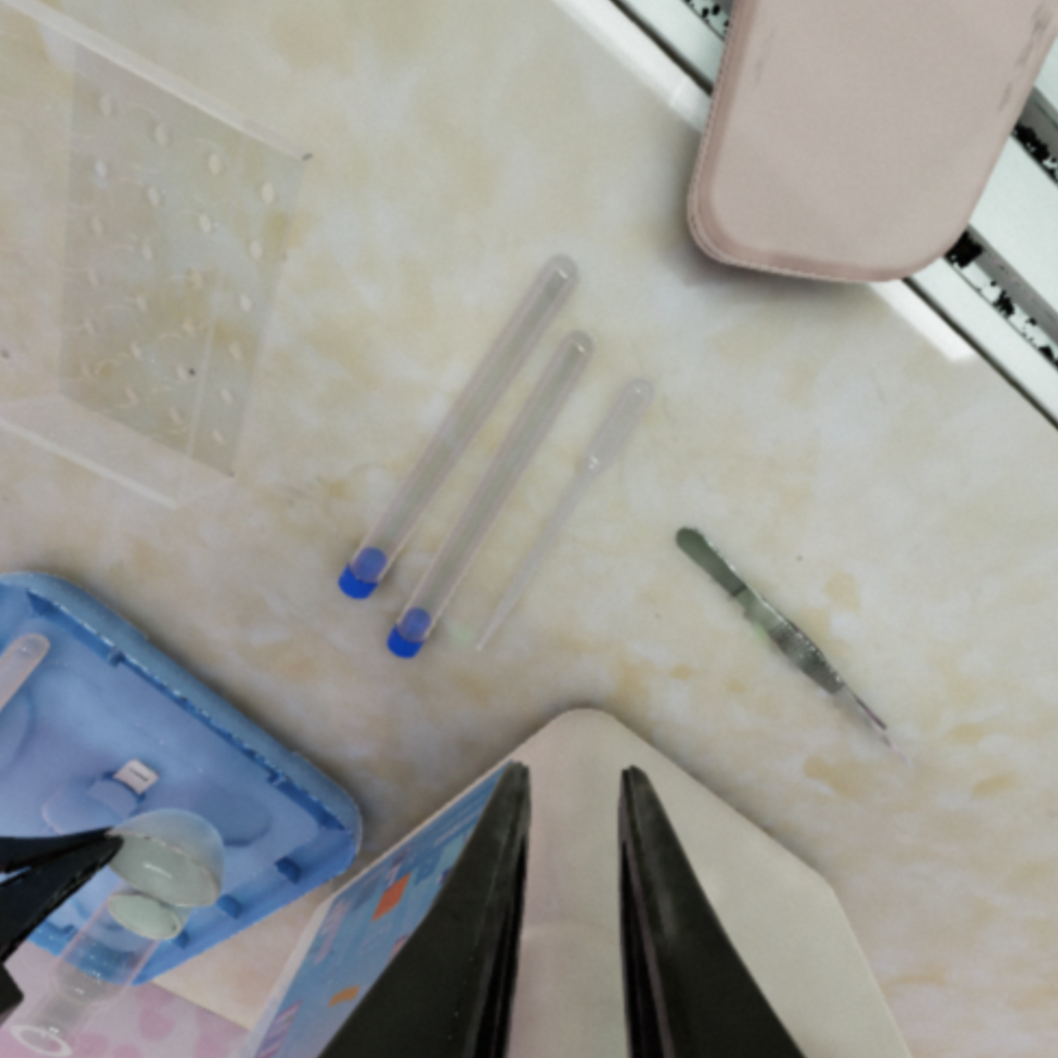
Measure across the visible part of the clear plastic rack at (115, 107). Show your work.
Real size ~ 13.2 cm
Opposite edges: (49, 450), (140, 56)
Apparent size = sqrt((140 - 49)**2 + (450 - 56)**2) = 404 px
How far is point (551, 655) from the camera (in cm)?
23.4
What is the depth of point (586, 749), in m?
0.21
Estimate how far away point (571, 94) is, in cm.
15.0
